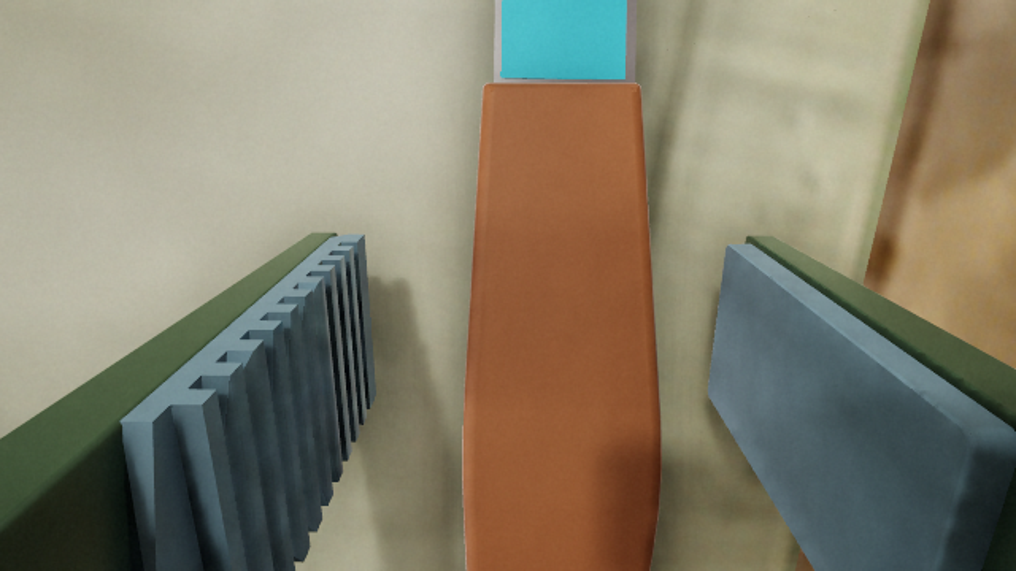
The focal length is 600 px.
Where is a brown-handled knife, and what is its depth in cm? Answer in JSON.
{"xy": [540, 164], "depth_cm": 8.5}
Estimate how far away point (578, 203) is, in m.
0.09
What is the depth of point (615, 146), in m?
0.09
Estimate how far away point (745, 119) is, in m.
0.09
